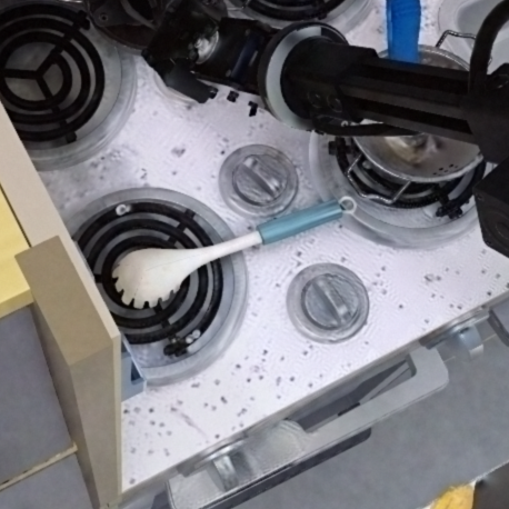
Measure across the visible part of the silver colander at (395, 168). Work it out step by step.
Real size ≈ 8.2 cm
Edges: (345, 170), (474, 167)
Apparent size = √((474 − 345)² + (170 − 167)²) = 129 px
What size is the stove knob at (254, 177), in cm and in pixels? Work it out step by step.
Real size ≈ 3.6 cm
Edges: (236, 168), (285, 192)
Apparent size = √((285 − 236)² + (192 − 168)²) = 55 px
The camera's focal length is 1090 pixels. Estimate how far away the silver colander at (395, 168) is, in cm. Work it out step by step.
Depth = focal length × real size / apparent size = 1090 × 8.2 / 129 = 69.3 cm
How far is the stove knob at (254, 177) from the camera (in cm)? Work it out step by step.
Depth = focal length × real size / apparent size = 1090 × 3.6 / 55 = 71.3 cm
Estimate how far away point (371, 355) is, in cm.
71.0
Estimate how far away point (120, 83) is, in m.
0.753
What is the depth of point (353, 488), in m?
1.277
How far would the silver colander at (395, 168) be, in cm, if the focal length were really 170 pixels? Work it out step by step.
Depth = focal length × real size / apparent size = 170 × 8.2 / 129 = 10.8 cm
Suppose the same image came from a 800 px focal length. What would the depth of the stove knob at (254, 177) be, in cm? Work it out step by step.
Depth = focal length × real size / apparent size = 800 × 3.6 / 55 = 52.4 cm
